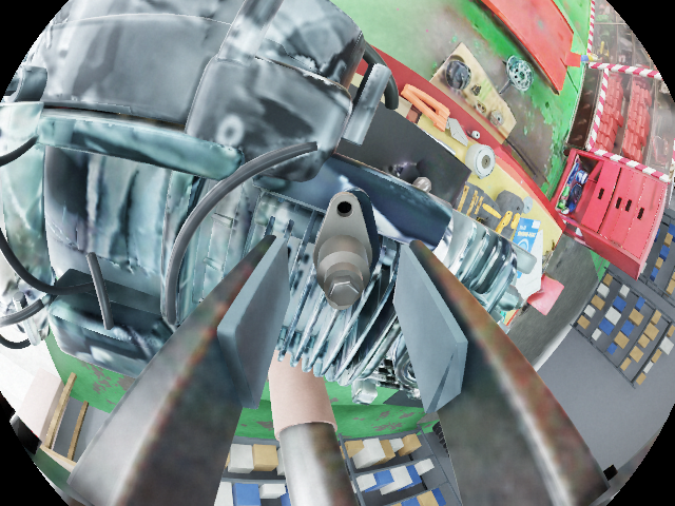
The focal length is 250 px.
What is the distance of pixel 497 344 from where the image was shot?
0.101 feet

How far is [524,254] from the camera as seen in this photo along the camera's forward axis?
0.118 metres

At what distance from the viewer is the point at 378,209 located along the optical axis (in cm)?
9.7

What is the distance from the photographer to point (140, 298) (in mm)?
110

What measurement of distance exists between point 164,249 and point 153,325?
1.63 inches

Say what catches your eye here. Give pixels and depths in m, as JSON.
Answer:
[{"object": "cam chain tensioner", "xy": [349, 273], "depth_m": 0.067}, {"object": "orange pliers", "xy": [408, 93], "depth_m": 0.379}, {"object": "thick grey ring", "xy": [485, 154], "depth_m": 0.458}]

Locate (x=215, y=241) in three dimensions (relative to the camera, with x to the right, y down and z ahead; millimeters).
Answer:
(-56, -5, 108)

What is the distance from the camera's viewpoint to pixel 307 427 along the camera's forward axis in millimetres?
533

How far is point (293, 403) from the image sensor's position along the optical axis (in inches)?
23.15

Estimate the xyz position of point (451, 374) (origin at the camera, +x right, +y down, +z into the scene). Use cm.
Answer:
(1.9, 2.0, 3.6)

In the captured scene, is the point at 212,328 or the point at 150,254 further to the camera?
the point at 150,254

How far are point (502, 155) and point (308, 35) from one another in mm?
623

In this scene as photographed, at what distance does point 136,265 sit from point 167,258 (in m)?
0.040

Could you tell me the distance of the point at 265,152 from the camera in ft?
0.267

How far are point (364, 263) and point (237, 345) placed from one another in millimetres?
46

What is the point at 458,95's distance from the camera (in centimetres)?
102.4

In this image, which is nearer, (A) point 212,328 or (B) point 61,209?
(A) point 212,328

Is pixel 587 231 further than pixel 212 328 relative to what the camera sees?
Yes
